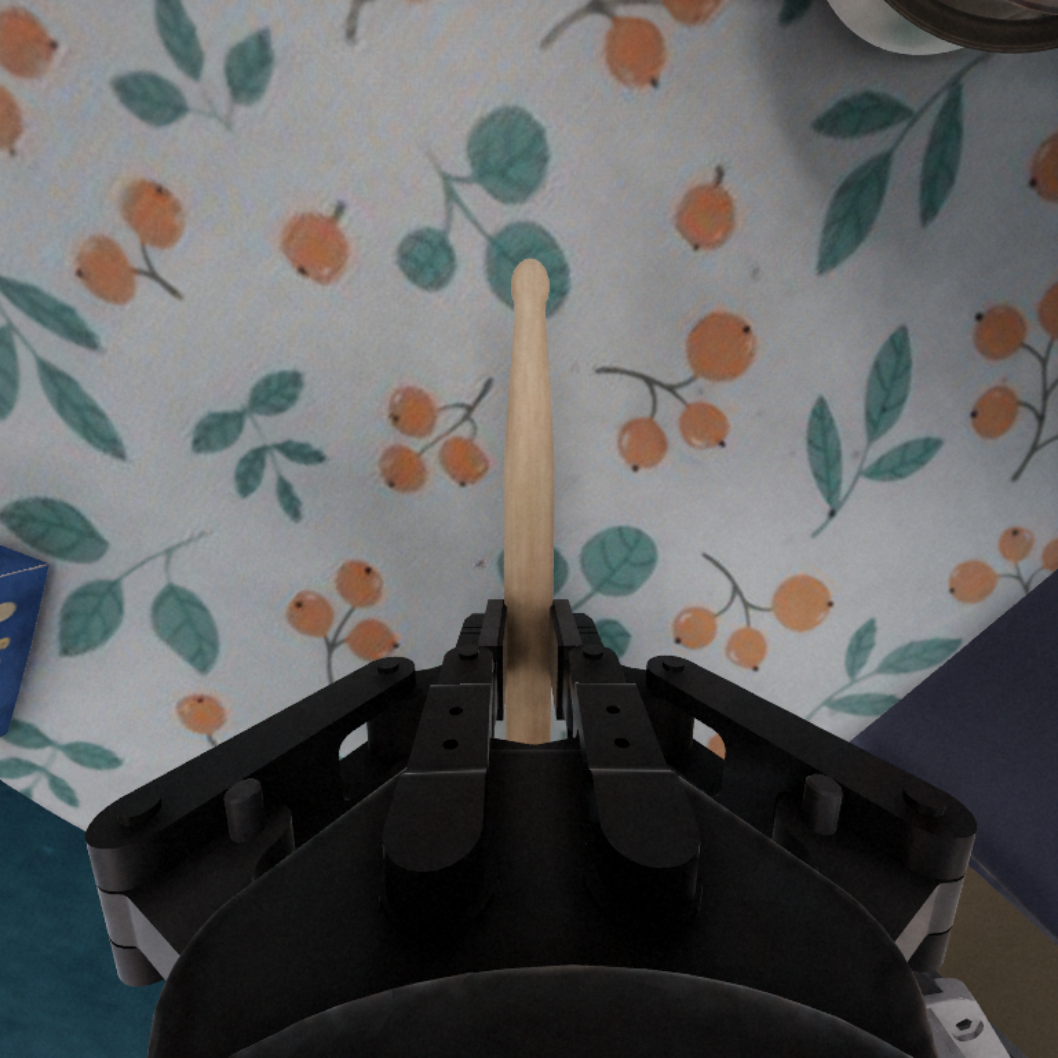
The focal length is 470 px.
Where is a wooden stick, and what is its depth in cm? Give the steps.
Pixel: (521, 598)
Opposite edges: (504, 501), (555, 501)
Span in pixels = 555 - 504 = 51 px
Real span ≈ 1.6 cm
Depth = focal length * real span / span in pixels = 470 * 1.6 / 51 = 14.7 cm
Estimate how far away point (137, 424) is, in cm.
19.1
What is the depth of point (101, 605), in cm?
20.9
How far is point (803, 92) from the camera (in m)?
0.17
